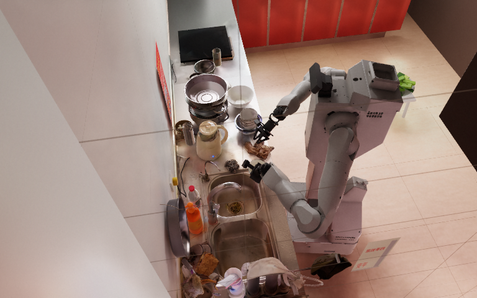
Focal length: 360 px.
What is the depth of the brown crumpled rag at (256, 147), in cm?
236.8
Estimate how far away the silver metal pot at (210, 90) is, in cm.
235.3
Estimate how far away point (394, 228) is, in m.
2.845
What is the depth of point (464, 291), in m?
2.539
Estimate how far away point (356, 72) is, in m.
1.716
